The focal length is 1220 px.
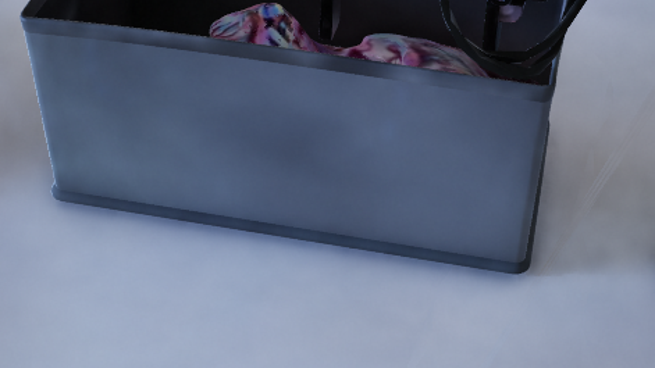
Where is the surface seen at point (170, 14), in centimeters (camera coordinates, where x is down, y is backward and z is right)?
(-11.2, -80.2, -10.4)

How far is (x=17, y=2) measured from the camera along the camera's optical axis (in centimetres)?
89.5

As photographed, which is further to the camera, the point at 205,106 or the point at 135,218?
the point at 135,218

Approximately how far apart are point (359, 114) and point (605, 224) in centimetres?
17.9

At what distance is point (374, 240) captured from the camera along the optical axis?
27.49 inches

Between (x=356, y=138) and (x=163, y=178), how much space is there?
0.404 ft

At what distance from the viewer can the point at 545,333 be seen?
0.659 meters

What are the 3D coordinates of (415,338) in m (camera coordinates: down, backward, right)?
(0.083, -0.655, 0.047)

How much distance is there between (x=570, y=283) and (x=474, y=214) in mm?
71

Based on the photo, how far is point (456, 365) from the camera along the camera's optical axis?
641 mm

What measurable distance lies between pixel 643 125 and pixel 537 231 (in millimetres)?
130

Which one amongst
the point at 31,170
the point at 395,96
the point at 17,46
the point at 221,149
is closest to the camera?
the point at 395,96

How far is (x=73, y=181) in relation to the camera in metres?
0.719

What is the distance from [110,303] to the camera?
670 mm

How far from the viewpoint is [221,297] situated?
0.675 metres

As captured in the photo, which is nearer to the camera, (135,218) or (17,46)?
(135,218)

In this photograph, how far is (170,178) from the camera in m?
0.702

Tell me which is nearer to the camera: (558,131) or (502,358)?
(502,358)

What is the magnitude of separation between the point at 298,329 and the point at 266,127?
0.112 metres

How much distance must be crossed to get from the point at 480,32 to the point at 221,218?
0.656ft

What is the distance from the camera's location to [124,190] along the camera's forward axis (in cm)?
71.6

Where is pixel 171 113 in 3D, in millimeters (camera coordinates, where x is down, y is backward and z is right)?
(-39, -671, -86)

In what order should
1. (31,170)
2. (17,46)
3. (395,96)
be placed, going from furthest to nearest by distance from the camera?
(17,46)
(31,170)
(395,96)
